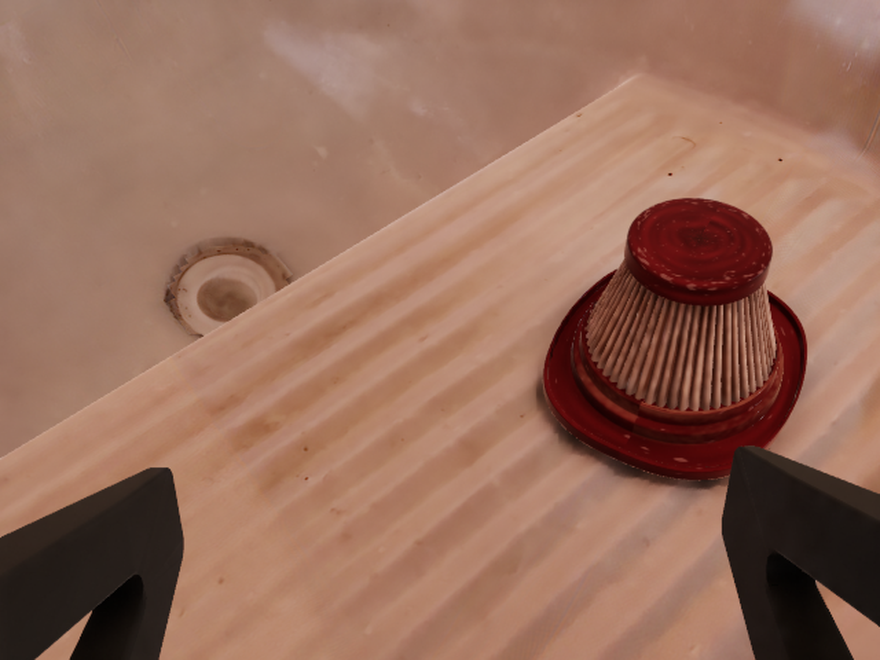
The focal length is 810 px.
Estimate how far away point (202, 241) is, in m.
0.52
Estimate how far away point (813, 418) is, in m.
0.30
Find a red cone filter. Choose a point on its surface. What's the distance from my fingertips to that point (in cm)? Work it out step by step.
Where the fingertips would meet: at (452, 496), depth ≈ 11.0 cm
Red cone filter: at (682, 321), depth ≈ 26.9 cm
Ahead = object depth - fingertip depth = 26.9 - 11.0 = 15.9 cm
Right of the fingertips ≈ 7.9 cm
Down from the fingertips ≈ -2.6 cm
Straight-line distance = √(ahead² + right² + down²) = √(15.9² + 7.9² + (-2.6)²) = 17.9 cm
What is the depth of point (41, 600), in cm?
7.4
